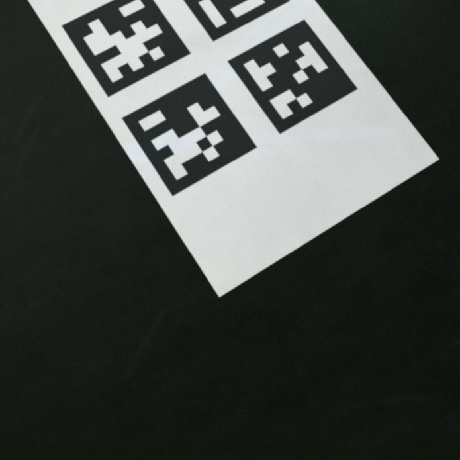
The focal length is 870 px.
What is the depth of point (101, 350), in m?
0.377
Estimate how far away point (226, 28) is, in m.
0.447
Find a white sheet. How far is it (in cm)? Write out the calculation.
Pixel: (296, 148)
Edge pixels: (112, 131), (314, 1)
Apparent size = √((314 - 112)² + (131 - 1)²) = 240 px
Actual size ≈ 12.7 cm
Distance from the camera = focal length · actual size / apparent size = 870 · 12.7 / 240 = 46.0 cm
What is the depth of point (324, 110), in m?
0.431
